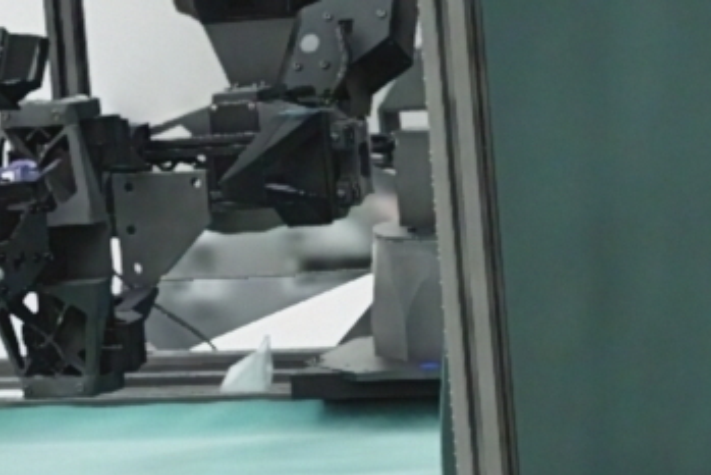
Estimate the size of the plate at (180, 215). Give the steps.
Actual size ≈ 5.4 cm
Edge pixels: (160, 171), (166, 274)
Size in the image = √((166 - 160)² + (274 - 171)²) = 103 px
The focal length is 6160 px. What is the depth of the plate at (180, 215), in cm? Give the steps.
Depth = focal length · actual size / size in the image = 6160 · 5.4 / 103 = 323.0 cm
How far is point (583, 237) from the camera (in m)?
2.650
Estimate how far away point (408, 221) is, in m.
3.623
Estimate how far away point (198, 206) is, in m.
3.178
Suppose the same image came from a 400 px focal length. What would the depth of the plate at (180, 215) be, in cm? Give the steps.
Depth = focal length · actual size / size in the image = 400 · 5.4 / 103 = 21.0 cm
